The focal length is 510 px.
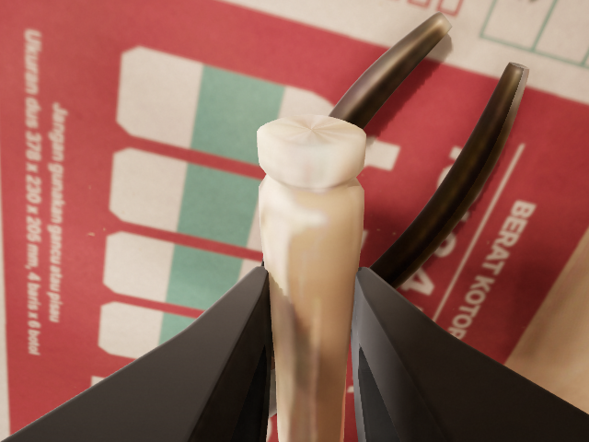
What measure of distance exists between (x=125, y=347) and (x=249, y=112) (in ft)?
0.317

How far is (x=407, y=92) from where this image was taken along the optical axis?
0.431 ft

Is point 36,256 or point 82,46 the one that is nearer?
point 82,46

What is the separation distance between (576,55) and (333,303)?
0.094 metres

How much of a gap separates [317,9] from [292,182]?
0.066 metres

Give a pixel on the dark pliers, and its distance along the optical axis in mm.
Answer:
(405, 256), 145 mm

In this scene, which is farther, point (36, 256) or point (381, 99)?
point (36, 256)

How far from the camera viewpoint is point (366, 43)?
0.126 meters

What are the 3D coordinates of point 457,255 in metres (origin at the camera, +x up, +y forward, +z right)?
(-0.011, 0.156, 0.051)

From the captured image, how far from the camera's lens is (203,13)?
0.405ft

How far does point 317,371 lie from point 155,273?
0.085 metres

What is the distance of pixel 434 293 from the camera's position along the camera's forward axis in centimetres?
16.3

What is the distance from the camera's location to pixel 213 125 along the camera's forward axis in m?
0.137

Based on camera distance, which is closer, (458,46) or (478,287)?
(458,46)

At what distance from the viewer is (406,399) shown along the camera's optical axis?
5.0cm

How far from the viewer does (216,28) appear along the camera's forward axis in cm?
12.5

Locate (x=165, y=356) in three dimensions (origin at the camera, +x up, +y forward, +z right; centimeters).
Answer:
(-1.4, 5.2, -1.3)

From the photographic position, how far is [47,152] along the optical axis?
0.143m
